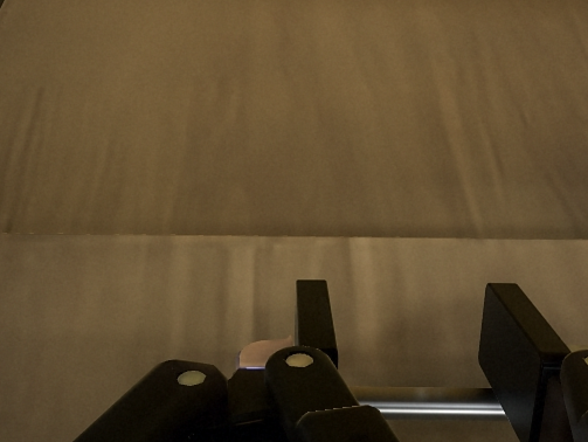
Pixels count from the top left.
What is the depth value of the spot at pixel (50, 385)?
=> approximately 19.4cm
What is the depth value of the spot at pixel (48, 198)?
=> approximately 36.6cm
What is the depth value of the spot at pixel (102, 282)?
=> approximately 21.9cm
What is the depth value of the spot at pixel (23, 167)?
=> approximately 38.1cm
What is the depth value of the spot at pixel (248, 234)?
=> approximately 35.3cm
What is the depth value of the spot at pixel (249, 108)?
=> approximately 42.1cm
